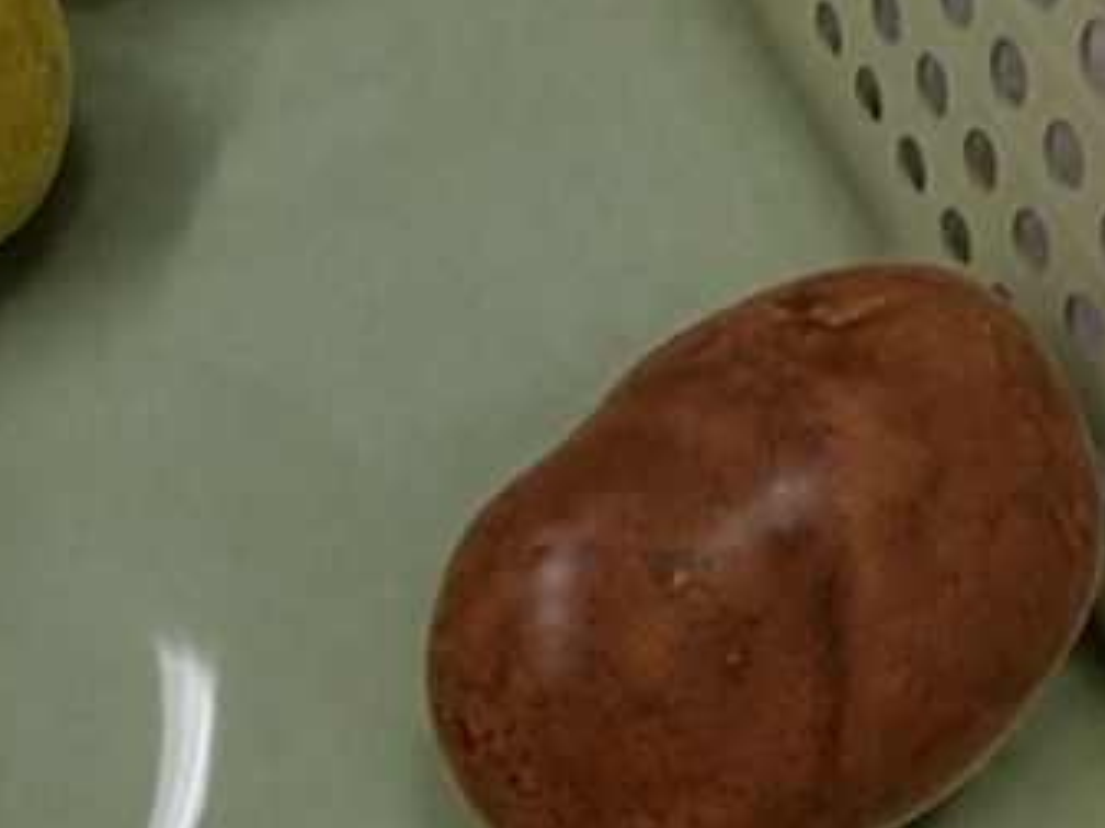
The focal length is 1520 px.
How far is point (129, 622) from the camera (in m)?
0.21
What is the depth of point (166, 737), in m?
0.20
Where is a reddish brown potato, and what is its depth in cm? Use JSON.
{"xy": [636, 717], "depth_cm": 15.6}
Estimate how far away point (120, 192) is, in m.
0.24
